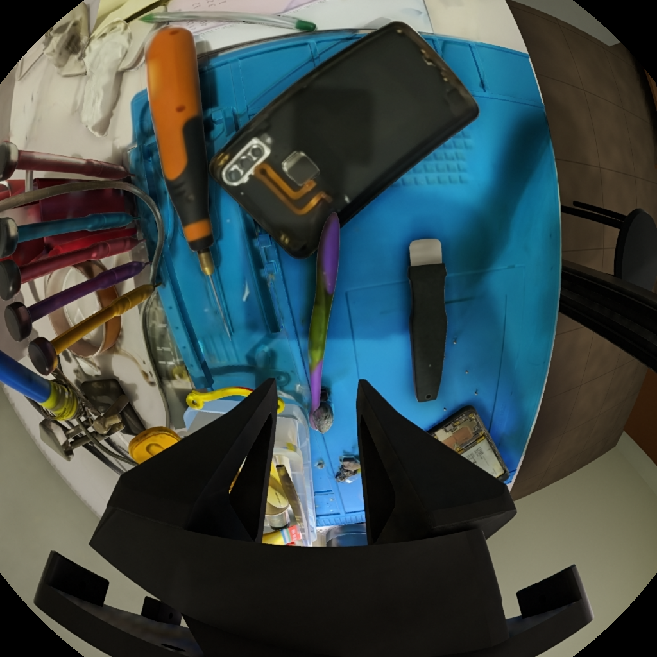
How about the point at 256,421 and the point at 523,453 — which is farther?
the point at 523,453

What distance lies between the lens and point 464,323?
190mm

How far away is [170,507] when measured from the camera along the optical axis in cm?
3.6

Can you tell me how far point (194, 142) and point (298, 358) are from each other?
154 millimetres

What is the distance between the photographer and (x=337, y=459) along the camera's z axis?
239mm

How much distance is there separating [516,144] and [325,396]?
23.5 centimetres

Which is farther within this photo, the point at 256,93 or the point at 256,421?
the point at 256,93

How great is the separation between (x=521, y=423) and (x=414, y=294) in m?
0.198

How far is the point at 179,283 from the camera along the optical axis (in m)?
0.175

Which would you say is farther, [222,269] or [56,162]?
[222,269]

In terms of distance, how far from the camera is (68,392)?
0.135 m

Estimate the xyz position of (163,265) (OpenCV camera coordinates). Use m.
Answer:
(-0.109, -0.041, 0.161)

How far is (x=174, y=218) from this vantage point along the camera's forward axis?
0.517ft

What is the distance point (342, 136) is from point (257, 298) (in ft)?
0.377

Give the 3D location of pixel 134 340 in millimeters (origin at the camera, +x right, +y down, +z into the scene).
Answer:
(-159, 10, 193)

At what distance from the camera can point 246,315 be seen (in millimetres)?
185

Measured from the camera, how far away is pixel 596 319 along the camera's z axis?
358mm
